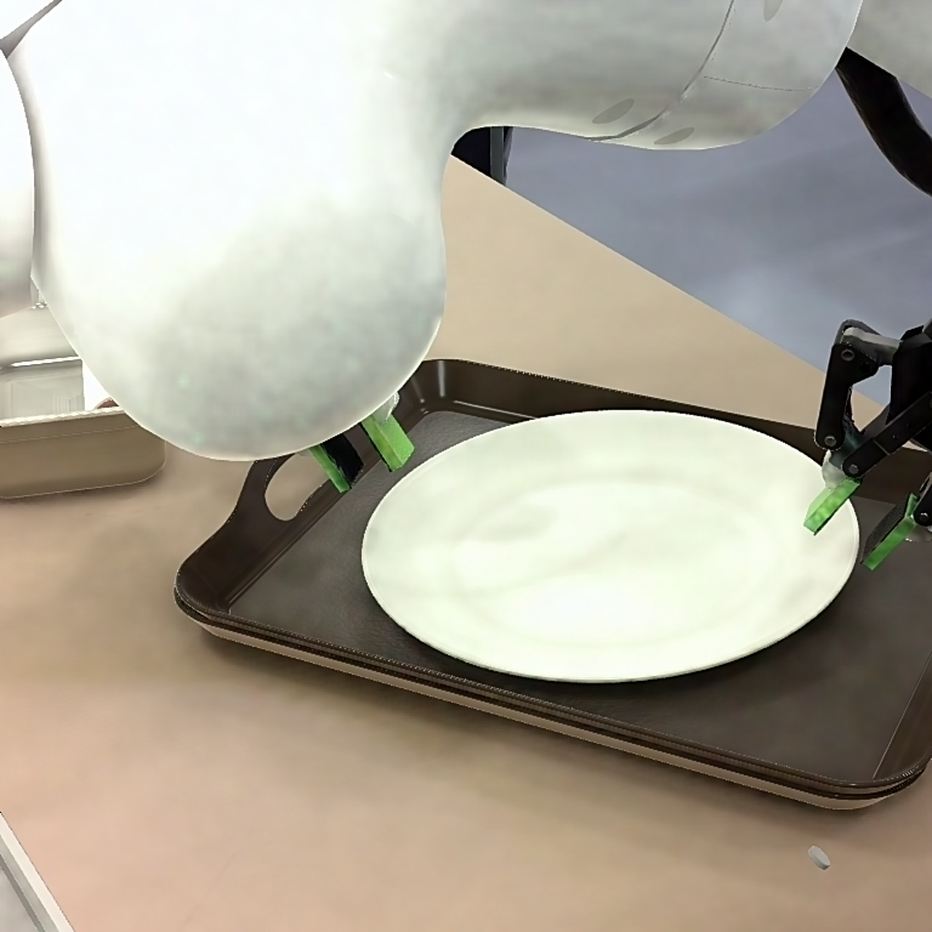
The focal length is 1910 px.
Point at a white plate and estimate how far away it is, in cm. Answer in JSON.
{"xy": [522, 505], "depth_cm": 106.1}
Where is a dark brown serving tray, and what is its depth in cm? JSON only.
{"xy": [731, 773], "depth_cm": 85.9}
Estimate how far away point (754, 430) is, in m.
1.102
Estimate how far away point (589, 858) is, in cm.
84.4
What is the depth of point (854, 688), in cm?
91.9
